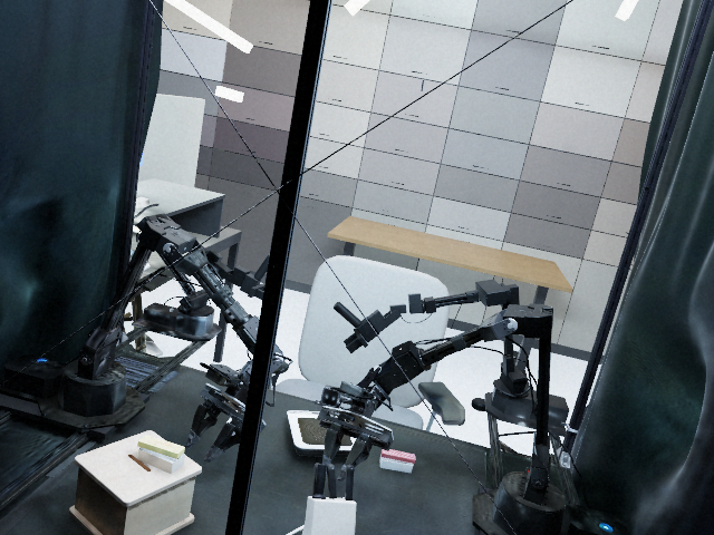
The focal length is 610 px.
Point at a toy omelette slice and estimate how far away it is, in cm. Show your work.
Pixel: (166, 448)
Edges: (139, 439), (182, 453)
Size in the image = sqrt((182 - 139)**2 + (453 - 439)**2) = 45 px
True size ~ 7.8 cm
Distance = focal length * true size / size in the image = 610 * 7.8 / 45 = 105.7 cm
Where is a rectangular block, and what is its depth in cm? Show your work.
Pixel: (145, 457)
Edges: (137, 457), (183, 464)
Size in the image = sqrt((183 - 137)**2 + (464 - 457)**2) = 47 px
True size ~ 7.9 cm
Distance = focal length * true size / size in the image = 610 * 7.9 / 47 = 102.5 cm
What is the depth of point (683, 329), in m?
1.11
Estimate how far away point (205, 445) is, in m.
1.30
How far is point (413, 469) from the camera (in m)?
1.37
